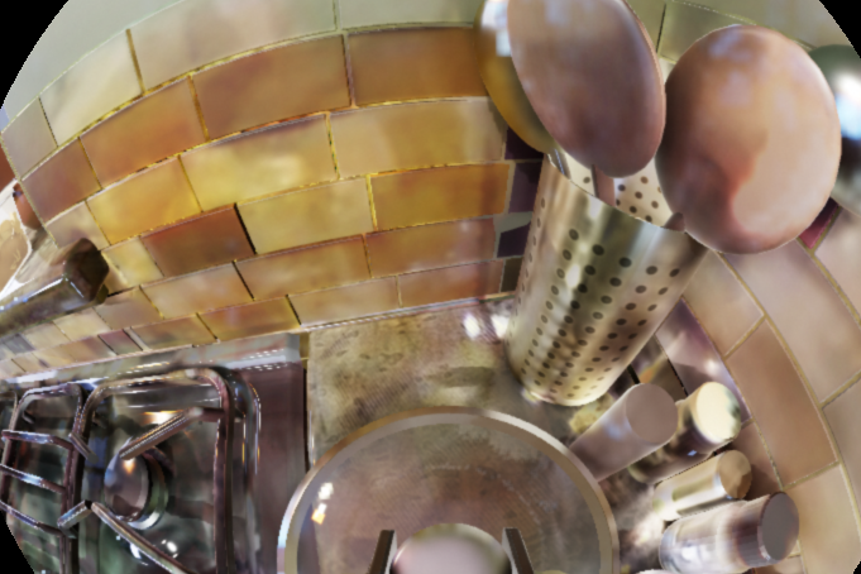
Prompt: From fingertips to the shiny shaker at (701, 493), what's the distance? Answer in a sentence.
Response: The distance separating the shiny shaker at (701, 493) from the fingertips is 16.6 cm.

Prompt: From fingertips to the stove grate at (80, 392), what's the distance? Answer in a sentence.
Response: The distance separating the stove grate at (80, 392) from the fingertips is 42.4 cm.

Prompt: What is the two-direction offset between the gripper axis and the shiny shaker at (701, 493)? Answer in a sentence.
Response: Aligning the claw with the shiny shaker at (701, 493) in the gripper's frame takes 16.3 cm right and 1.8 cm down.

